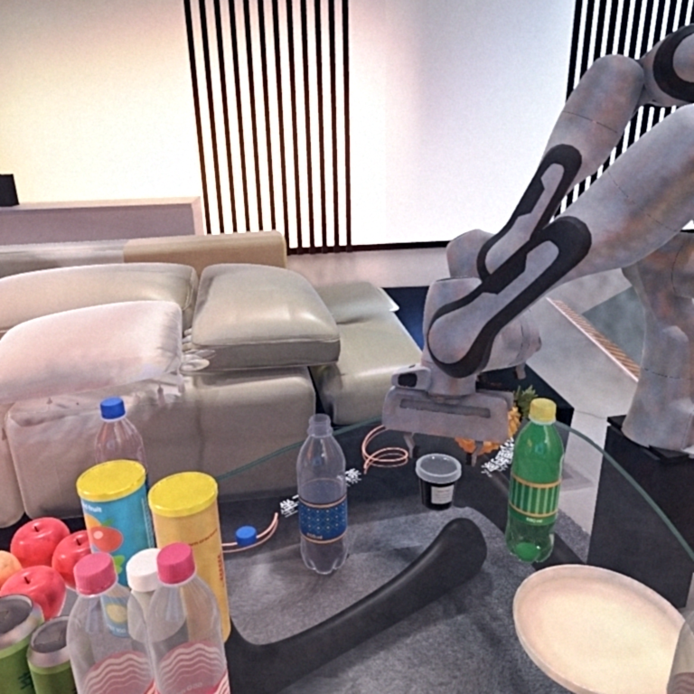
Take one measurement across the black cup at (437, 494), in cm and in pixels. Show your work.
Real size ≈ 5.3 cm
Edge pixels: (420, 493), (454, 495)
Apparent size = √((454 − 420)² + (495 − 493)²) = 34 px
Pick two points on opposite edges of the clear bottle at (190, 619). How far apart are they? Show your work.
Real size ≈ 6.2 cm
Edge pixels: (145, 624), (220, 616)
Apparent size = √((220 − 145)² + (624 − 616)²) = 75 px
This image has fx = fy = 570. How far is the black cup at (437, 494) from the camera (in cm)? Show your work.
Depth = focal length × real size ÷ apparent size = 570 × 5.3 ÷ 34 = 88.9 cm
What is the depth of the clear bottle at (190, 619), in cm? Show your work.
Depth = focal length × real size ÷ apparent size = 570 × 6.2 ÷ 75 = 47.1 cm
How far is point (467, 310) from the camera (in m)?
0.728
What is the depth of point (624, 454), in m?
1.120
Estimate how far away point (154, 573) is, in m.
0.539
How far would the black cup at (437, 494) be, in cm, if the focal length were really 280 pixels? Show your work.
Depth = focal length × real size ÷ apparent size = 280 × 5.3 ÷ 34 = 43.6 cm
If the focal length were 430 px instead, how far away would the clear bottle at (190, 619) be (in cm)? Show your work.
Depth = focal length × real size ÷ apparent size = 430 × 6.2 ÷ 75 = 35.5 cm
